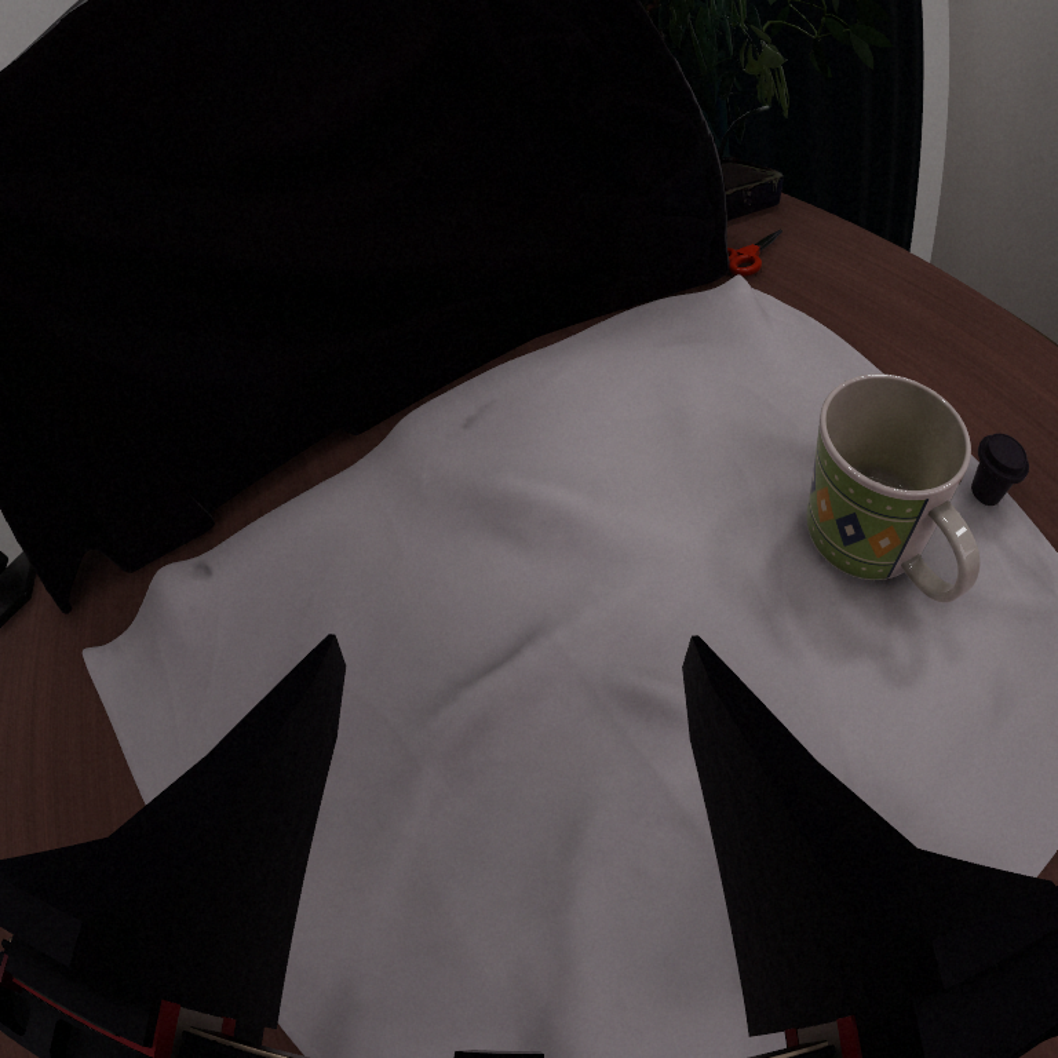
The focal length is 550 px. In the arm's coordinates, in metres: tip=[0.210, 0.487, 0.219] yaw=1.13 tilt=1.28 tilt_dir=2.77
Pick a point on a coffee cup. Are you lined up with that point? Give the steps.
Coffee cup: pixel (875, 526)
Where the gripper would land, going straight down: (608, 787)
Error right in the image ≈ 0.146 m
Error up in the image ≈ 0.092 m
Image right, in the arm's axes = (cos(yaw), sin(yaw)) = (cos(1.13), sin(1.13)) = (0.427, 0.904)
Image up, in the arm's axes = (-sin(yaw), cos(yaw)) = (-0.904, 0.427)
Move = error right · image right + error up · image up = 0.146 · (0.427, 0.904) + 0.092 · (-0.904, 0.427) = (-0.021, 0.171) m
New position = tip + move = (0.210, 0.487) + (-0.021, 0.171) = (0.189, 0.658) m
Distance to move = √((-0.021)² + 0.171²) = 0.172 m
Lined up (within 0.02 m)? 0.172 ≥ 0.02, so no
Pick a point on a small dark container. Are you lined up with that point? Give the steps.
Small dark container: pixel (993, 481)
Where the gripper would land, going straight down: (608, 787)
Error right in the image ≈ 0.257 m
Error up in the image ≈ 0.126 m
Image right, in the arm's axes = (cos(yaw), sin(yaw)) = (cos(1.13), sin(1.13)) = (0.427, 0.904)
Image up, in the arm's axes = (-sin(yaw), cos(yaw)) = (-0.904, 0.427)
Move = error right · image right + error up · image up = 0.257 · (0.427, 0.904) + 0.126 · (-0.904, 0.427) = (-0.004, 0.286) m
New position = tip + move = (0.210, 0.487) + (-0.004, 0.286) = (0.206, 0.773) m
Distance to move = √((-0.004)² + 0.286²) = 0.286 m
Lined up (within 0.02 m)? 0.286 ≥ 0.02, so no
